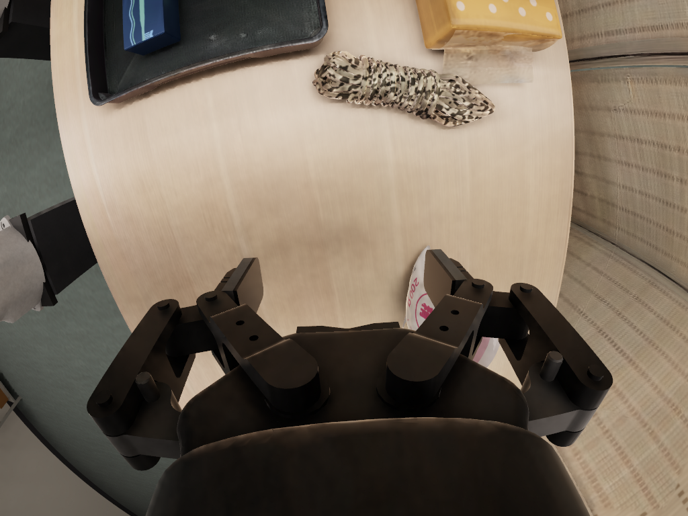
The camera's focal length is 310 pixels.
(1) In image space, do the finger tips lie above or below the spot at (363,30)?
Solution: below
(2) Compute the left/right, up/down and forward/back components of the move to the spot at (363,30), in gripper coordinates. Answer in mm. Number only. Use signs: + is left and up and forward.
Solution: (-27, 185, 186)
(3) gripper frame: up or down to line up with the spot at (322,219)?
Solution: down
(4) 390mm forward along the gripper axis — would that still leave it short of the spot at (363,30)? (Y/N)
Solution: N
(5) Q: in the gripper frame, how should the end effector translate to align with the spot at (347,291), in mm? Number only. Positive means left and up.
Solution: (-11, -122)
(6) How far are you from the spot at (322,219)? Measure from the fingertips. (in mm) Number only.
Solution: 195
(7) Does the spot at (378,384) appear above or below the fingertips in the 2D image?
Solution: below
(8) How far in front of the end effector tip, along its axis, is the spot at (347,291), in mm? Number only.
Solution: 196
